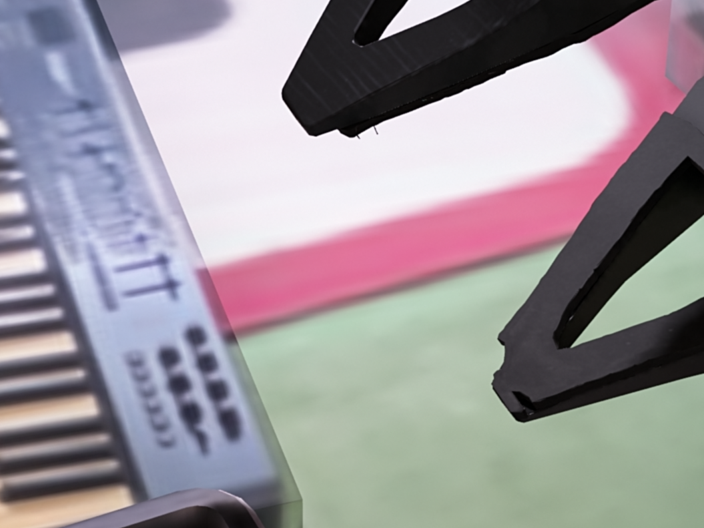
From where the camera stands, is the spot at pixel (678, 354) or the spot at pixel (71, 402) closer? The spot at pixel (678, 354)
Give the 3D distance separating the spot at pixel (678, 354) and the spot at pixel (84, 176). 1.8 m
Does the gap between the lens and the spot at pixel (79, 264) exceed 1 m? Yes
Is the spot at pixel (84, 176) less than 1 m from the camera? No
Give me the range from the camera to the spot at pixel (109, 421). 2.1 m
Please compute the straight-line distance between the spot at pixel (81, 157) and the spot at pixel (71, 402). 0.3 m
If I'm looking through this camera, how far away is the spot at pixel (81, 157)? 2.4 m
